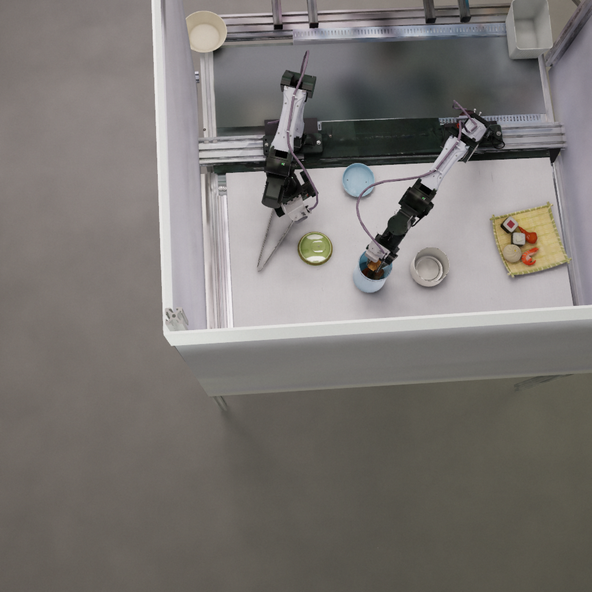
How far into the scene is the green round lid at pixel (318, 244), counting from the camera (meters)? 2.56
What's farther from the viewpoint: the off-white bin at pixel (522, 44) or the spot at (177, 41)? off-white bin at pixel (522, 44)
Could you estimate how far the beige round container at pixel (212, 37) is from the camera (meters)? 2.72
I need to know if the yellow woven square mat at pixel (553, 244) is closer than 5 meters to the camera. Yes
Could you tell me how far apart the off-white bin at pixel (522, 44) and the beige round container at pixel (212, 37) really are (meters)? 1.08
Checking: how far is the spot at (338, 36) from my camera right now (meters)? 2.73
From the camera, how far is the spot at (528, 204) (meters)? 2.63
